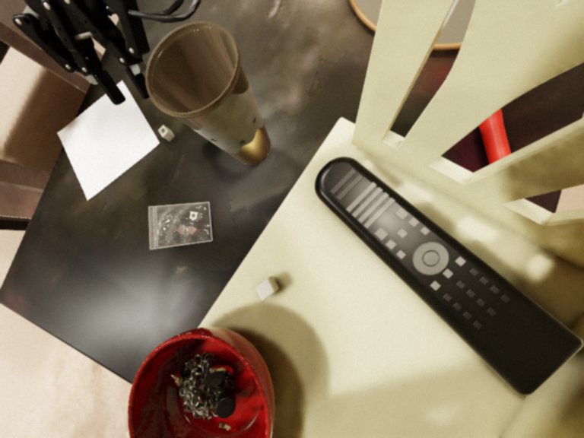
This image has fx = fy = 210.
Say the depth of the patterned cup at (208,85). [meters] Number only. 0.252
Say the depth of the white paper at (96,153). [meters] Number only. 0.394
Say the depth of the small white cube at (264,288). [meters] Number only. 0.200
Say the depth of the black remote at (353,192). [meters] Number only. 0.192
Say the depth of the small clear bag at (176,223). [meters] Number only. 0.327
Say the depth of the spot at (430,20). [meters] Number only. 0.088
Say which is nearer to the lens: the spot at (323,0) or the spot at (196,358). spot at (196,358)
